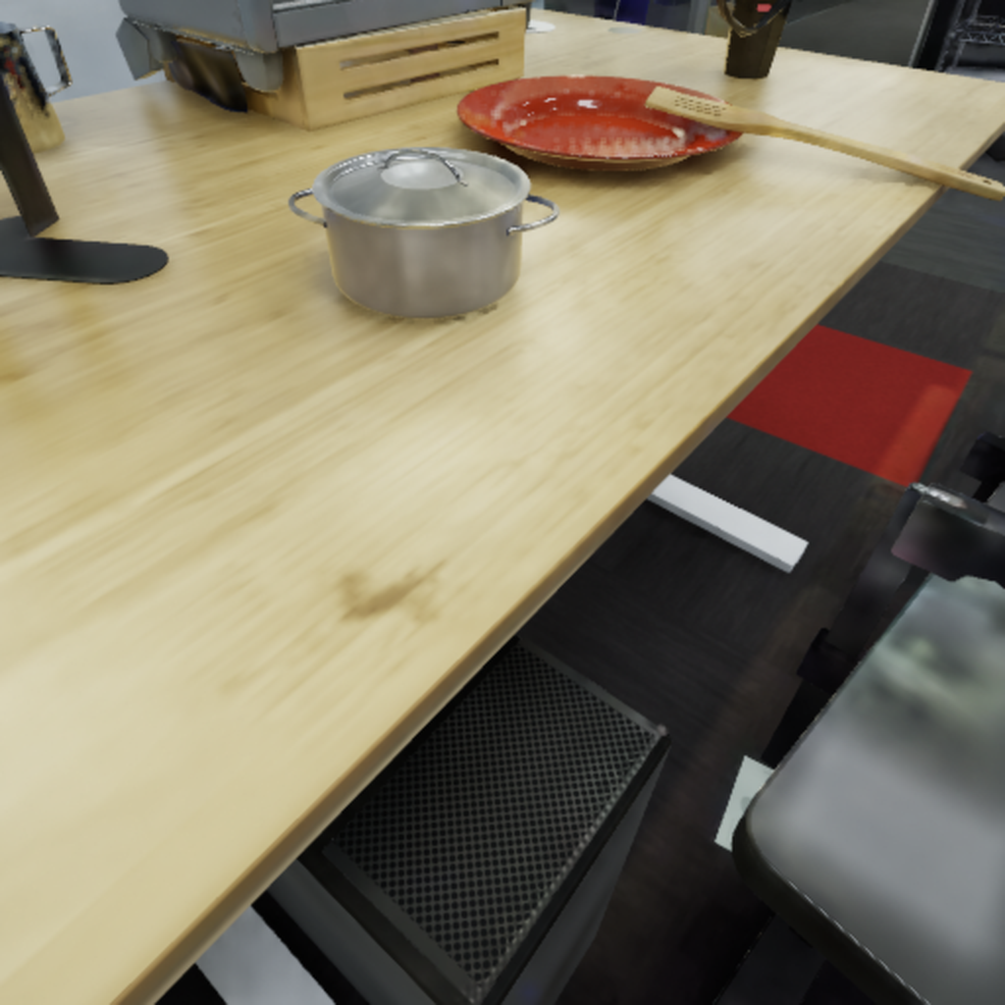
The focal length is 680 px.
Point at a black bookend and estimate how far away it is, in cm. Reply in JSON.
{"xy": [18, 256], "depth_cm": 43.1}
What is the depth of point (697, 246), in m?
0.466
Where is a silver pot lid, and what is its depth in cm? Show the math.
Pixel: (413, 183)
Edges: (312, 187), (529, 187)
Size in pixels = 529 - 312 = 217 px
Actual size ~ 11.9 cm
Depth = focal length * actual size / size in pixels = 680 * 11.9 / 217 = 37.3 cm
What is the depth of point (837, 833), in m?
0.247
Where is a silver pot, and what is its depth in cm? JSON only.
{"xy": [401, 277], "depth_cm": 36.3}
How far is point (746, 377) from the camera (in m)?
0.353
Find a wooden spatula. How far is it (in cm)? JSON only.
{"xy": [701, 110], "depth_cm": 58.3}
